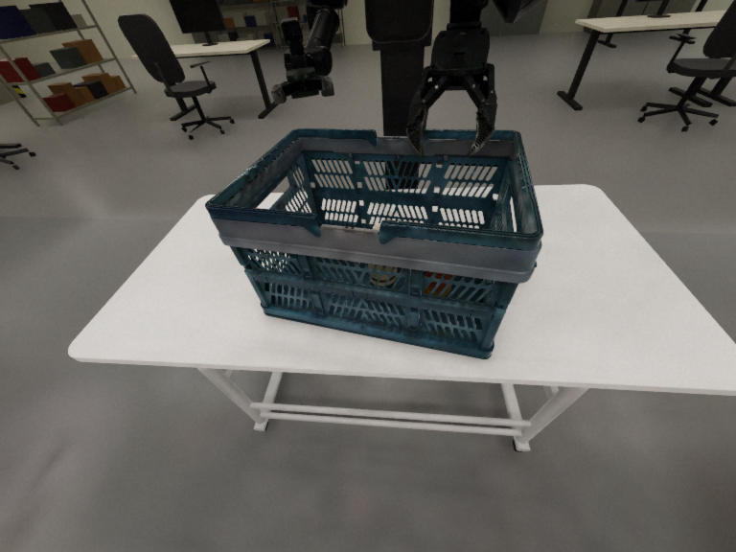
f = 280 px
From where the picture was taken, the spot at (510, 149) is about 50 cm away.
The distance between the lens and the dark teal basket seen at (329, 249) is 38 cm.
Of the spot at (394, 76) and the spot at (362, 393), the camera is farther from the spot at (362, 393).
